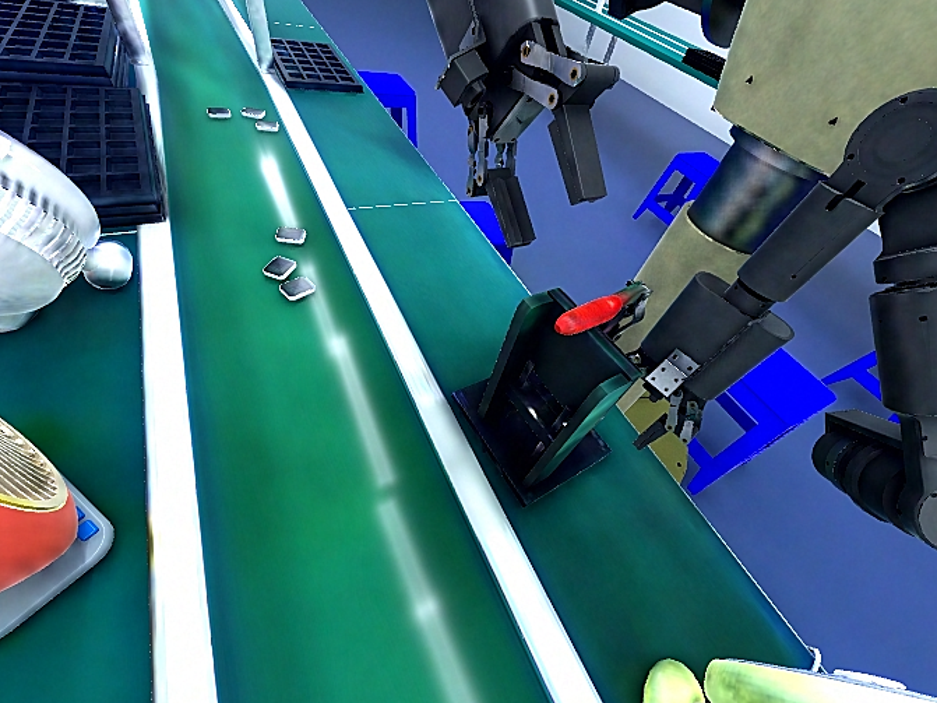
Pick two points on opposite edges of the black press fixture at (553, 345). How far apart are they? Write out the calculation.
Real size ≈ 13.9 cm
Edges: (523, 299), (601, 420)
Size in pixels = sqrt((601 - 523)^2 + (420 - 299)^2) = 144 px
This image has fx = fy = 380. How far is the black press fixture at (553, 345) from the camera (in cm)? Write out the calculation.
Depth = focal length * real size / size in pixels = 380 * 13.9 / 144 = 36.7 cm
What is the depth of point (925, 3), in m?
0.323
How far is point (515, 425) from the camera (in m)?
0.523
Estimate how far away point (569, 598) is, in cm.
41.6
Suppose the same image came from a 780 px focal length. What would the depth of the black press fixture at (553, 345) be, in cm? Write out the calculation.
Depth = focal length * real size / size in pixels = 780 * 13.9 / 144 = 75.3 cm
